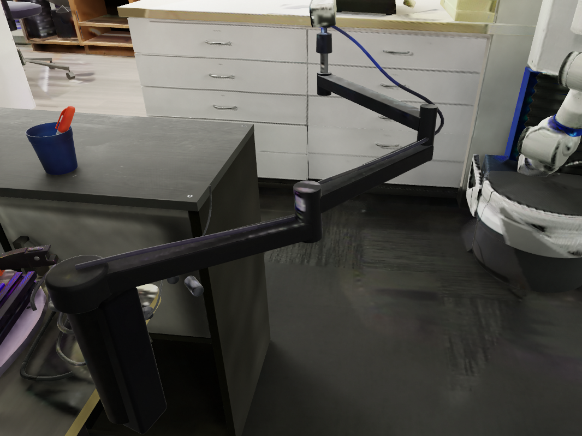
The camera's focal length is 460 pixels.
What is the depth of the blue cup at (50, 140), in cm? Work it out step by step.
True size ≈ 10.4 cm
Edges: (47, 122), (57, 175)
Size in the image = √((57 − 47)² + (175 − 122)²) = 54 px
Depth = focal length × true size ÷ size in the image = 460 × 10.4 ÷ 54 = 88.6 cm
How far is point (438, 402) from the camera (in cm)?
136.0
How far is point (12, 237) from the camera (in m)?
0.89
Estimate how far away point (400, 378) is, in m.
1.43
